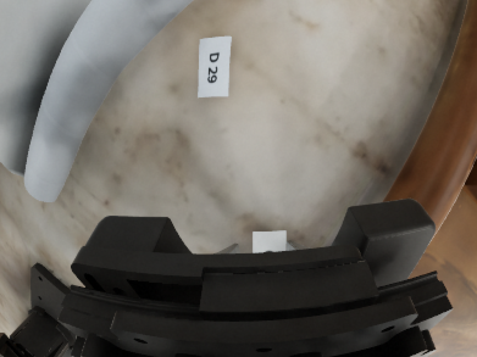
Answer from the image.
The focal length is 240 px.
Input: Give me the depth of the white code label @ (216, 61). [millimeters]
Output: 135 millimeters
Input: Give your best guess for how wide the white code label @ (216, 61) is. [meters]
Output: 0.018 meters
